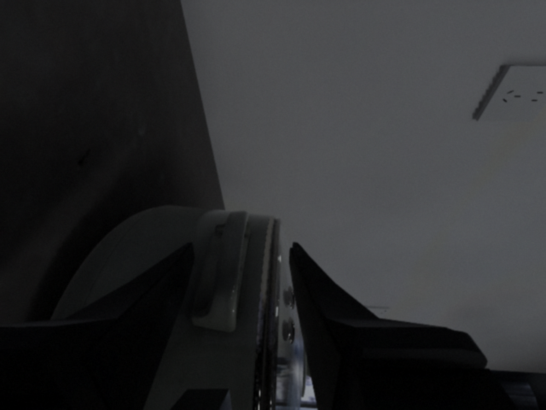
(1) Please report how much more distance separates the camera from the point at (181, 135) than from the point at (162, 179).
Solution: The front-to-back separation from the point at (162, 179) back to the point at (181, 135) is 5.1 centimeters.
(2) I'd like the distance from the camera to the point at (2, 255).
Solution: In this image, the depth of the point at (2, 255) is roughly 13.9 centimeters.
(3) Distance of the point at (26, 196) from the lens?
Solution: Measured from the camera, the point at (26, 196) is 15.1 centimeters away.
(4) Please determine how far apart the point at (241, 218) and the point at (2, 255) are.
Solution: From the point at (241, 218) to the point at (2, 255) it is 12.4 centimeters.
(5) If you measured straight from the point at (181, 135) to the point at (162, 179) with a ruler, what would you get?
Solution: A straight line from the point at (181, 135) to the point at (162, 179) would be 8.3 centimeters long.
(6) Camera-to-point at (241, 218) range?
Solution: The estimated depth of the point at (241, 218) from the camera is 15.0 centimeters.
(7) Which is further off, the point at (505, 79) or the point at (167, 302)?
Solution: Comparing how far the point at (505, 79) and the point at (167, 302) are from the camera, the farther is the point at (505, 79).
